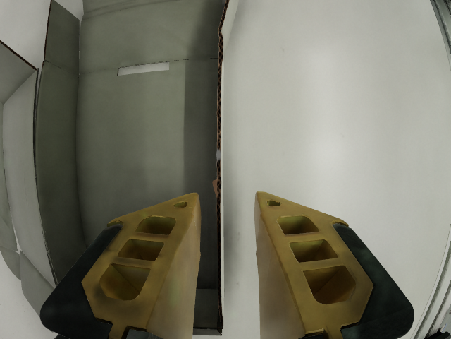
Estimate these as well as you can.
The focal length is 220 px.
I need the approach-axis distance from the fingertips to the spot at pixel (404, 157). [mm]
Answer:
41 mm
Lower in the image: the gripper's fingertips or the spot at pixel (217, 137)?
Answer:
the gripper's fingertips
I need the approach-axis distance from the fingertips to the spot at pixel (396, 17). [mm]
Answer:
110 mm
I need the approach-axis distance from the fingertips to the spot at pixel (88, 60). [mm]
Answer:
77 mm
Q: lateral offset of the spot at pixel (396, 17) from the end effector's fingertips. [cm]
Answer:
14.2 cm to the right
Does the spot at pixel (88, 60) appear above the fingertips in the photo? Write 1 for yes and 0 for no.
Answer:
1
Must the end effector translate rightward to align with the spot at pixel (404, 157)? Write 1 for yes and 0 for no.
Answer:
1
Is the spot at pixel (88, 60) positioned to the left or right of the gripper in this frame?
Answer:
left
